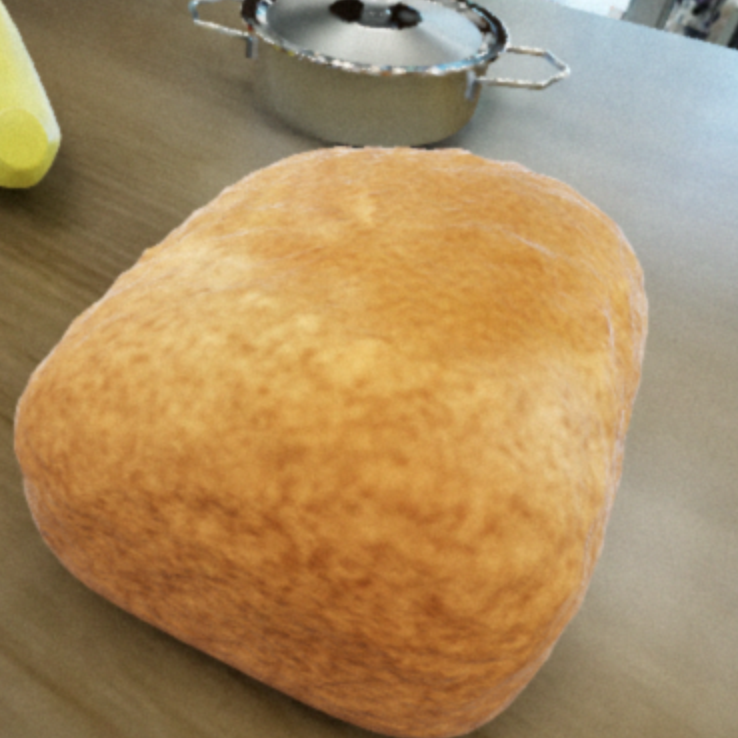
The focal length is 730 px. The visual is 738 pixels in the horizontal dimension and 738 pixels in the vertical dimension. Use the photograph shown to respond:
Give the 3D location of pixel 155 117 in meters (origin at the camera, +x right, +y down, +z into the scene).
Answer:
(-0.080, -0.093, 0.270)

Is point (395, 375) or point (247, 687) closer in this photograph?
point (395, 375)

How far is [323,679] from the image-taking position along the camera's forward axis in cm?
9.7

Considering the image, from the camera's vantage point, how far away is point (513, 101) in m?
0.323

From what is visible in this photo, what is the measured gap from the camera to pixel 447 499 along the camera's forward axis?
8.1cm

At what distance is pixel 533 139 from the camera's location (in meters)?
0.298

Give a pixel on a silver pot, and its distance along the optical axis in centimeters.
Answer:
[423,103], 26.4 centimeters

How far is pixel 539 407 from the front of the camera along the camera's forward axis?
9.3 centimetres

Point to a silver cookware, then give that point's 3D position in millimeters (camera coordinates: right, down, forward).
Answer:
[323,17], at (-18, -127, 275)

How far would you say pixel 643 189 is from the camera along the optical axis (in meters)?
0.279

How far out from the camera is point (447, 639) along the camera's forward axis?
0.085m

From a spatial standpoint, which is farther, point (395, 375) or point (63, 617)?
point (63, 617)

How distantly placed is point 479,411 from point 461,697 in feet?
0.123

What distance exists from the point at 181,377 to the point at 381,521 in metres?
0.031

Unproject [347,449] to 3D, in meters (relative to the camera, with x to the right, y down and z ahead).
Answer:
(-0.003, 0.009, 0.082)

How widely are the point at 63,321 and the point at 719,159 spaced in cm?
25.5

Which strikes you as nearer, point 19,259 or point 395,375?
point 395,375

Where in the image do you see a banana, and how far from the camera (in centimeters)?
(3, 103), 20.0 centimeters

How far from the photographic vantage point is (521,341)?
0.320 ft

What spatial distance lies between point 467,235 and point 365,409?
0.125 feet
